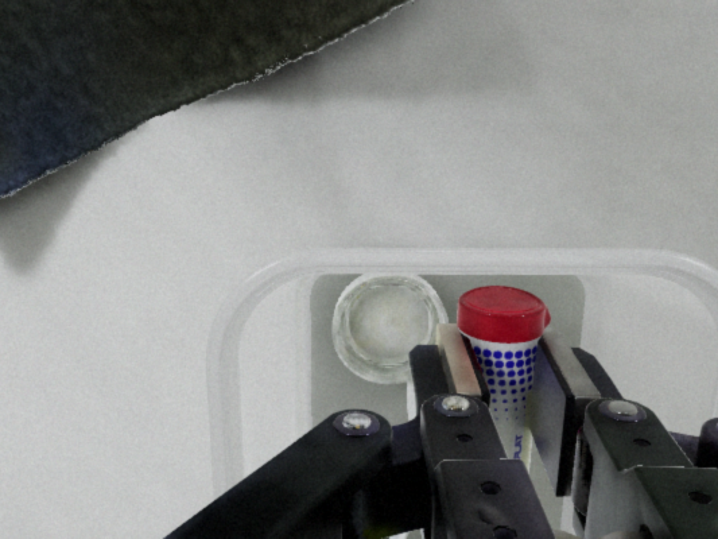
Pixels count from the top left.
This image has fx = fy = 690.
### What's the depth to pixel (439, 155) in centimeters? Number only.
18.5

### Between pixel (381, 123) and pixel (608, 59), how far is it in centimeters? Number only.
6.0

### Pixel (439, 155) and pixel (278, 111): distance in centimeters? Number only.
4.5

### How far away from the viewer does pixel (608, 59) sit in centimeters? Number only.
17.9

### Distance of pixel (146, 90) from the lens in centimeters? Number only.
17.8

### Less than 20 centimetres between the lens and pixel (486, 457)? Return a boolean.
True

